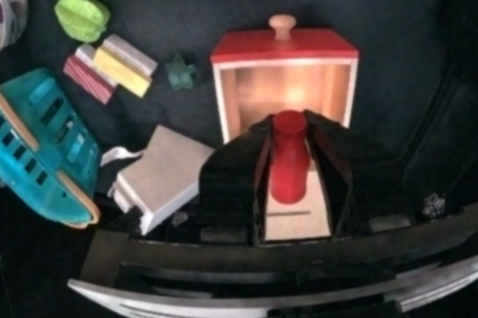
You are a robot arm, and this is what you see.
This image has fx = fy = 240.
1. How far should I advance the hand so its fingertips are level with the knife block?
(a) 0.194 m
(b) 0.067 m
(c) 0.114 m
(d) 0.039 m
b
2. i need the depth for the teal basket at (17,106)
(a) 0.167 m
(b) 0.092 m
a
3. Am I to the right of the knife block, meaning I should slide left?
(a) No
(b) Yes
b
